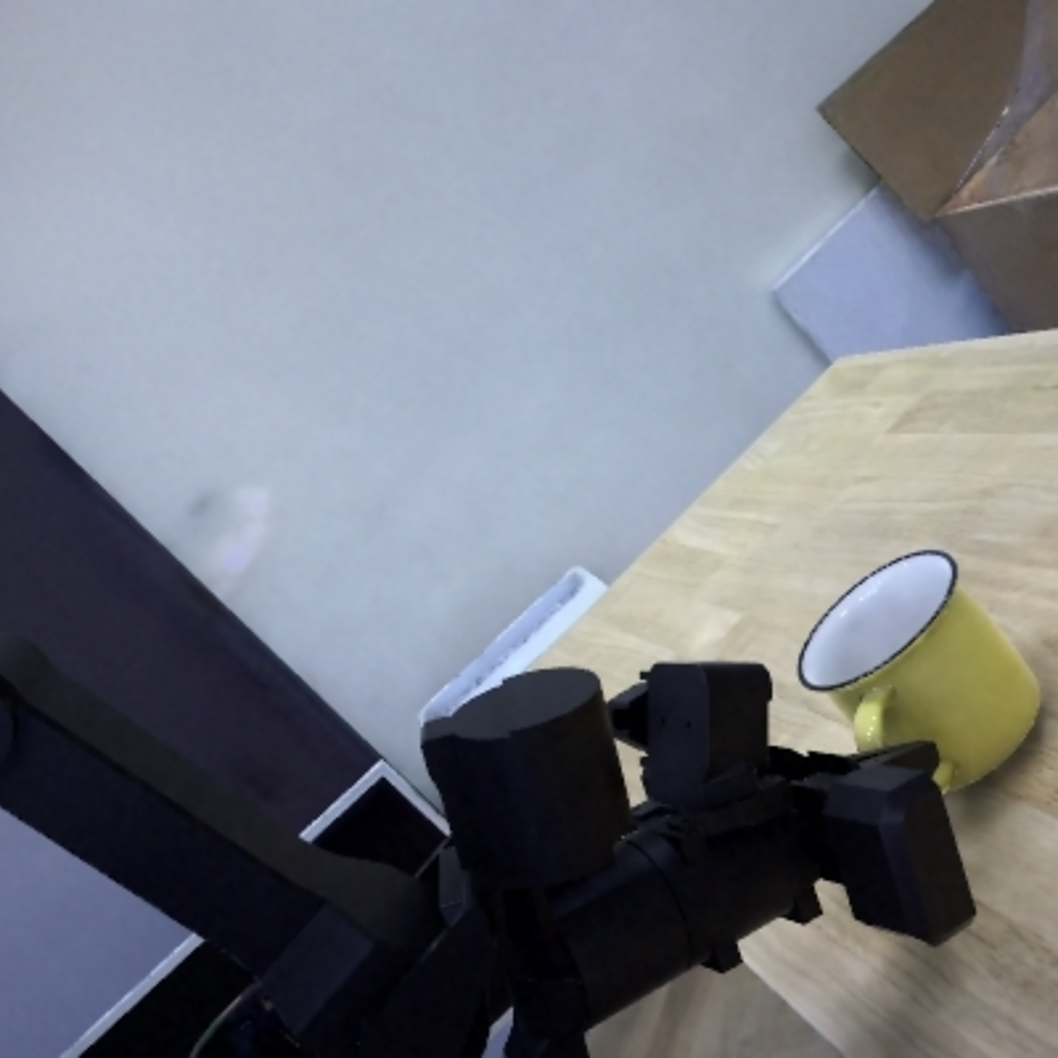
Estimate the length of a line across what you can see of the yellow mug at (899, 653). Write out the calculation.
True size ≈ 11.9 cm
Endpoints: (854, 587), (983, 774)
Apparent size = √((983 - 854)² + (774 - 587)²) = 227 px
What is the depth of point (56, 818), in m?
0.453
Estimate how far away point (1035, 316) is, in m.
2.341
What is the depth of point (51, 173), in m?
2.005
